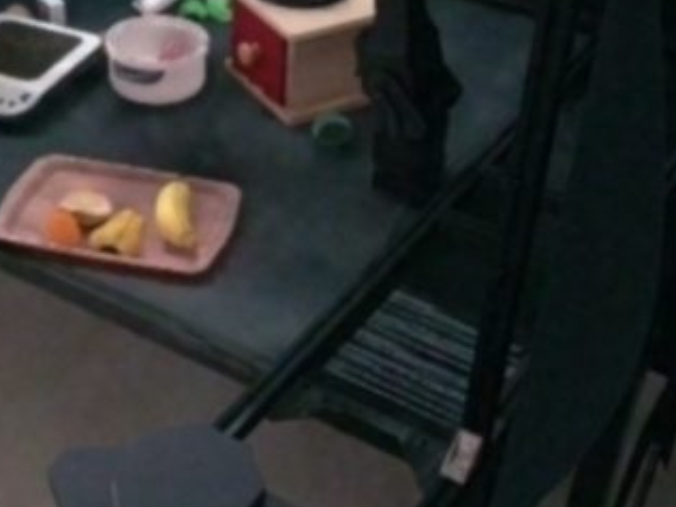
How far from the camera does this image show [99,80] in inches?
55.42

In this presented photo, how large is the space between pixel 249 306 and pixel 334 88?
357 mm

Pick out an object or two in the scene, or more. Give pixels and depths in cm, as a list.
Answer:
- yellow banana (174, 221): 114.8 cm

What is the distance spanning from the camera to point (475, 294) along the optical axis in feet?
3.756

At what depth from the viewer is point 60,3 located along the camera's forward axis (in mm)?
1489

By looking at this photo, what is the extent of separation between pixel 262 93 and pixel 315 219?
0.228 metres

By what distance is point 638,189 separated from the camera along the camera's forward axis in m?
0.646

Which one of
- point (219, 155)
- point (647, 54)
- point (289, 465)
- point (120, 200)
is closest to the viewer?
point (647, 54)

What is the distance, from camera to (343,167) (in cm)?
129.4

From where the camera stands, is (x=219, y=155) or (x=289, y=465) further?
(x=289, y=465)

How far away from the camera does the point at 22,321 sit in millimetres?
2208

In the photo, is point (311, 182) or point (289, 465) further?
point (289, 465)

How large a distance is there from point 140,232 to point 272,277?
13.4cm

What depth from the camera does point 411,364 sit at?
106.2 cm

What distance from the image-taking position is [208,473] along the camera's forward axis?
32.93 inches

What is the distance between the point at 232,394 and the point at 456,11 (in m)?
0.812

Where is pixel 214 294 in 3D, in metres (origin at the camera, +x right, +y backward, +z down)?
(-0.111, -1.116, 0.037)

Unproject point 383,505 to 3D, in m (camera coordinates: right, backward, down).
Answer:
(0.069, -1.932, 0.390)
